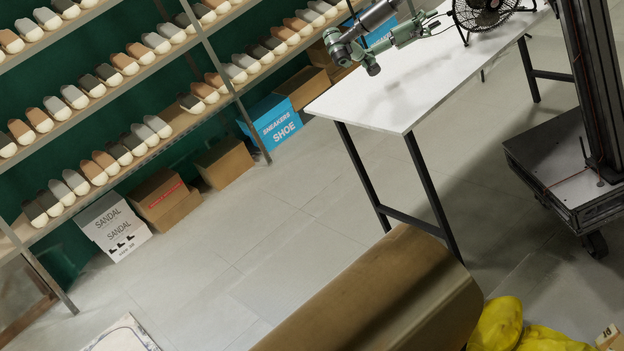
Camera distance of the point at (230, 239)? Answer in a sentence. From the lens, the point at (230, 239) is about 13.0 ft away.
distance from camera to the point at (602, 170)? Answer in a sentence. The picture puts the point at (602, 170) at a depth of 8.5 ft.
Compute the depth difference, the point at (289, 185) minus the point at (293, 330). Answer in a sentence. Seen from the camera, the point at (289, 185) lies further off than the point at (293, 330) by about 5.9 ft.
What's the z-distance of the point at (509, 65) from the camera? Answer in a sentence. In camera coordinates, the point at (509, 65) has a depth of 13.9 ft.
